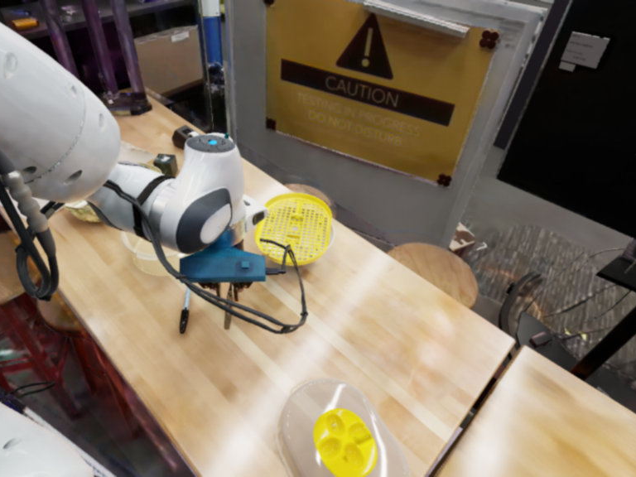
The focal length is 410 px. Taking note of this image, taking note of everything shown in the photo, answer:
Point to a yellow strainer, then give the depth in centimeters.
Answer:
[288,196], 97.4 centimeters

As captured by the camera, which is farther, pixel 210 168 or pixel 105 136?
pixel 210 168

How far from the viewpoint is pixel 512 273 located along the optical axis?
2.348 m

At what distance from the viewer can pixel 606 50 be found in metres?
1.218

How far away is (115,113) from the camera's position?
52.91 inches

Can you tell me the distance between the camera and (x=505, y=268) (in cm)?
237.3

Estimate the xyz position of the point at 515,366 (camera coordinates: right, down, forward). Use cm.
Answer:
(37.3, 24.3, 78.2)

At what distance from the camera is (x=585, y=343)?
2.035 metres

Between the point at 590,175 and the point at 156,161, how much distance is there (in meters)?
1.398

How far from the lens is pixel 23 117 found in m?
0.272

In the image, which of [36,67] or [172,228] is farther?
[172,228]

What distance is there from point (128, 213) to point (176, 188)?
7.4 centimetres

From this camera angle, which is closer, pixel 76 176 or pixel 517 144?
pixel 76 176

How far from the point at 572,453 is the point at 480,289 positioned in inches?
64.37

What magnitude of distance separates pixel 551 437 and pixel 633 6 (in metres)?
1.167

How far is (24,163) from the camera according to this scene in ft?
0.958

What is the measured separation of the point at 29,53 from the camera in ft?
0.910

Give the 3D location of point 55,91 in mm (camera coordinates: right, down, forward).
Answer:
(-191, -106, 290)
